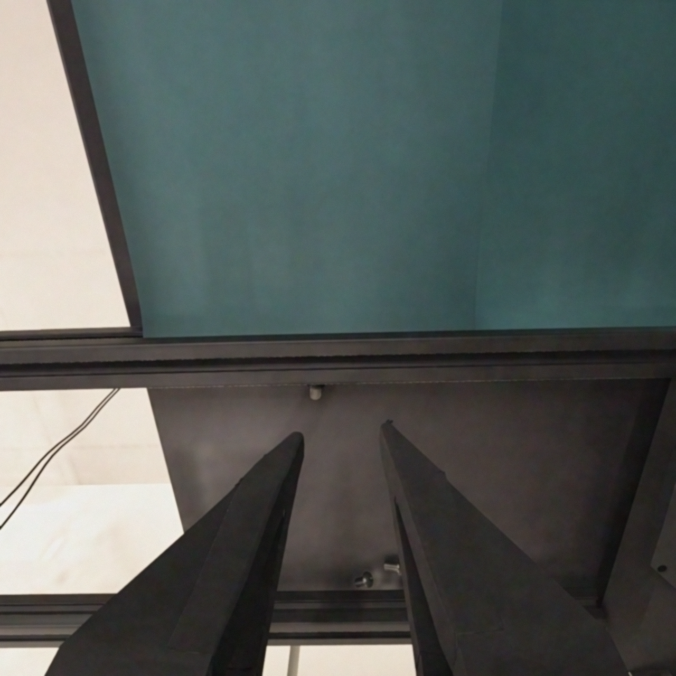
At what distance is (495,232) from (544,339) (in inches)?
1.78

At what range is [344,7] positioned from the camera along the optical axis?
0.445 feet

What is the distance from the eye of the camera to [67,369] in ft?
0.580

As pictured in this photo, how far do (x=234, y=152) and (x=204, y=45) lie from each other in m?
0.033

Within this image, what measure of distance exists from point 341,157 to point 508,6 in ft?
0.224

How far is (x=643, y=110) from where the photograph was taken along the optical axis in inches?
5.76

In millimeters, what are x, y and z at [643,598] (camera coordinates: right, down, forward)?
(143, 122, 201)

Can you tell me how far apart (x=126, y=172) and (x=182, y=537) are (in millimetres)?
129

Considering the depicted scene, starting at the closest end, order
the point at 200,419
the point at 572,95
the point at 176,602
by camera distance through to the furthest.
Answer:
the point at 176,602 < the point at 572,95 < the point at 200,419

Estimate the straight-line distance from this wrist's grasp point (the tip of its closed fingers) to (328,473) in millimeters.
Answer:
88

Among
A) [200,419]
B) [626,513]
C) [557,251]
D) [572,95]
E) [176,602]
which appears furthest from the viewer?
[626,513]

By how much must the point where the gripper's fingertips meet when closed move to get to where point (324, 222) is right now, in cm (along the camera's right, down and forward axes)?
(-0.7, -7.6, 2.3)

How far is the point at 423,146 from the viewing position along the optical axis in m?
0.151

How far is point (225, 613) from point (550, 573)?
240 millimetres

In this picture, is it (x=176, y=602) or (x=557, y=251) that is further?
(x=557, y=251)

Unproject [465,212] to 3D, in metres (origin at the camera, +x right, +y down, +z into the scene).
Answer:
(0.047, -0.047, 0.160)

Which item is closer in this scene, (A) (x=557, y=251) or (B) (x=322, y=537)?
(A) (x=557, y=251)

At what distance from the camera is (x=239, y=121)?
0.149 m

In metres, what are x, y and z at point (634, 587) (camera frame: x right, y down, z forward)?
(0.143, 0.120, 0.207)

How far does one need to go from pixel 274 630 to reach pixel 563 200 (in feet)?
0.834

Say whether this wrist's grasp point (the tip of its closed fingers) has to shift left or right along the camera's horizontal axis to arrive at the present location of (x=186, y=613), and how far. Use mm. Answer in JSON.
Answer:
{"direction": "left", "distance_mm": 27}

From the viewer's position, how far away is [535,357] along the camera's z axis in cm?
17.4

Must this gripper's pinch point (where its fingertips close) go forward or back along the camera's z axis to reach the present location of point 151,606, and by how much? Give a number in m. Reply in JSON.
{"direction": "back", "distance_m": 0.065}

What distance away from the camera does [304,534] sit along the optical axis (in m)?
0.236

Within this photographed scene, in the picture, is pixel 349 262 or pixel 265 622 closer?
pixel 265 622

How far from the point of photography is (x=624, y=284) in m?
0.170

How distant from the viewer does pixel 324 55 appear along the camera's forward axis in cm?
14.1
